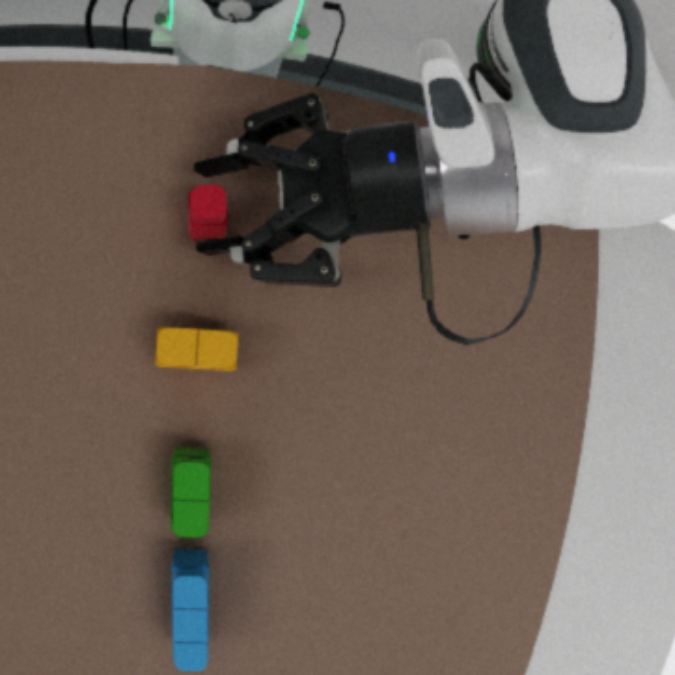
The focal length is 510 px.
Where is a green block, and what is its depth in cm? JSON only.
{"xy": [183, 502], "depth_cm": 35.8}
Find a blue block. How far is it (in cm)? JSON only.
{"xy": [194, 629], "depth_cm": 36.1}
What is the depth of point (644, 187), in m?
0.234
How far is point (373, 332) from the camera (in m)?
0.439
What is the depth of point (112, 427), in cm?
39.9
